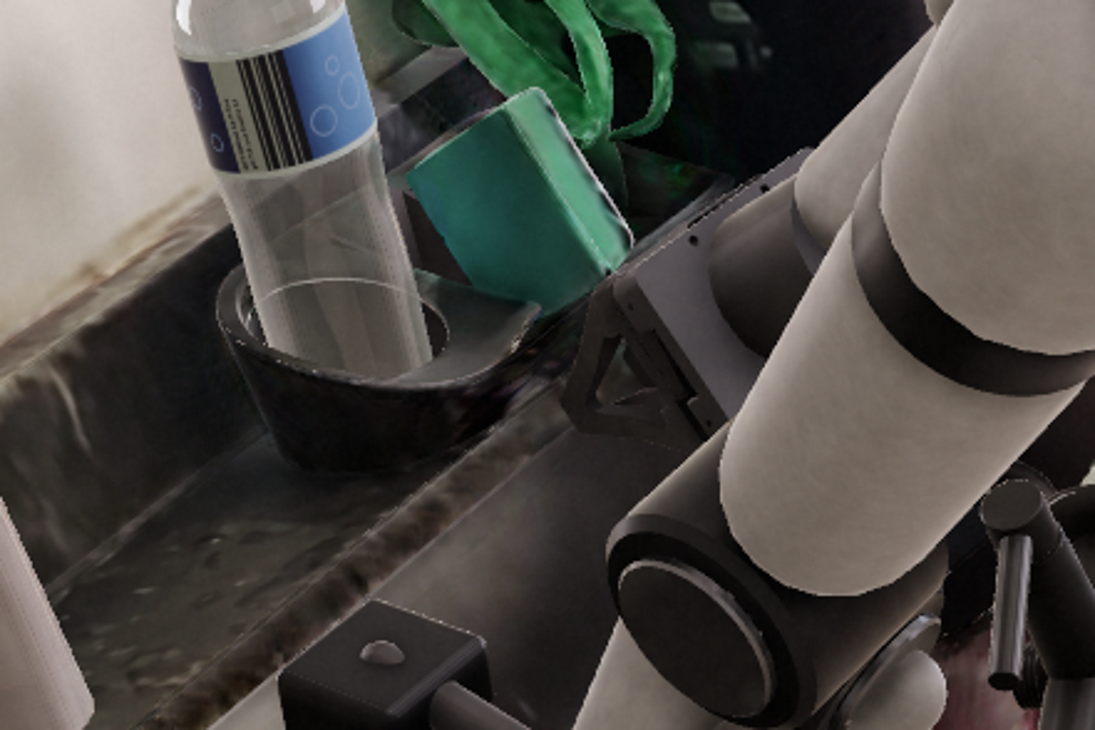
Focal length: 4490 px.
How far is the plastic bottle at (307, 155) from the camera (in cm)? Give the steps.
Physical span ≈ 6.0 cm
Edge pixels: (216, 182), (379, 135)
Apparent span = √((379 − 216)² + (182 − 135)²) = 170 px
Distance = focal length × physical span ÷ apparent span = 4490 × 6.0 ÷ 170 = 158.5 cm
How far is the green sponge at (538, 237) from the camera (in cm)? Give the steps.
Physical span ≈ 7.4 cm
Edge pixels: (469, 127), (577, 300)
Apparent span = √((577 − 469)² + (300 − 127)²) = 204 px
Distance = focal length × physical span ÷ apparent span = 4490 × 7.4 ÷ 204 = 162.9 cm
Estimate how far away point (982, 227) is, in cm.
86.9
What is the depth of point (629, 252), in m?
1.636
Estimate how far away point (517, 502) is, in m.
1.649
